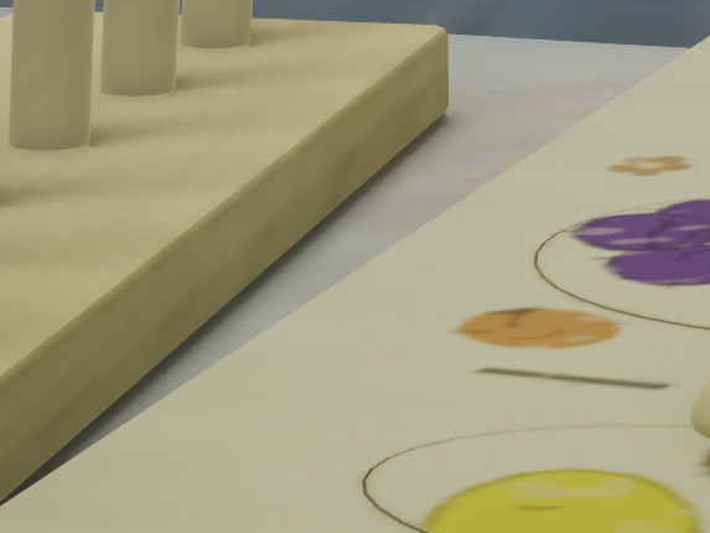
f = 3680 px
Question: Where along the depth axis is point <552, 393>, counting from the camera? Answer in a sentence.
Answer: Point <552, 393> is at a depth of 11.8 inches.

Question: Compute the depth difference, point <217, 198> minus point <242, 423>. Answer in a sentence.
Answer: With point <242, 423> set to zero depth, point <217, 198> sits at 2.2 inches.

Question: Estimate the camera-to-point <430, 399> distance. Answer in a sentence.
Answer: The camera sees point <430, 399> at a depth of 11.7 inches.

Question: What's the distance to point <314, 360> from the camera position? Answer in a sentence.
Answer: Looking through the camera, point <314, 360> is about 12.2 inches away.

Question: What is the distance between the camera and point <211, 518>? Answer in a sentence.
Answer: The camera sees point <211, 518> at a depth of 10.6 inches.

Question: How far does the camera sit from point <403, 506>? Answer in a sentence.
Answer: The camera is separated from point <403, 506> by 10.7 inches.

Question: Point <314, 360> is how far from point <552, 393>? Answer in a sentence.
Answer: The actual distance between point <552, 393> and point <314, 360> is close to 0.9 inches.

